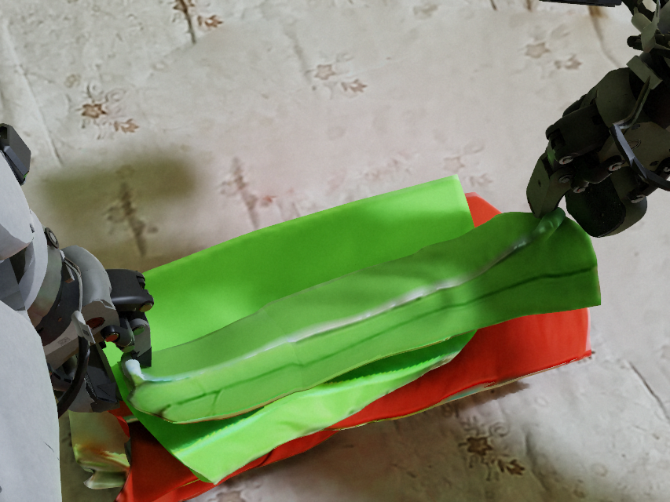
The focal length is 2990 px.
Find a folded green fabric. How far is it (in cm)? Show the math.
Position in the image: (378, 300)
Endpoints: (127, 388), (592, 246)
Size in the image = √((592 − 127)² + (388 − 246)²) = 486 px
True size ≈ 30.2 cm
Distance = focal length × true size / size in the image = 2990 × 30.2 / 486 = 185.8 cm
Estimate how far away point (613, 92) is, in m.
1.698
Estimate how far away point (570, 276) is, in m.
1.788
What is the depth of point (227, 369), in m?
1.709
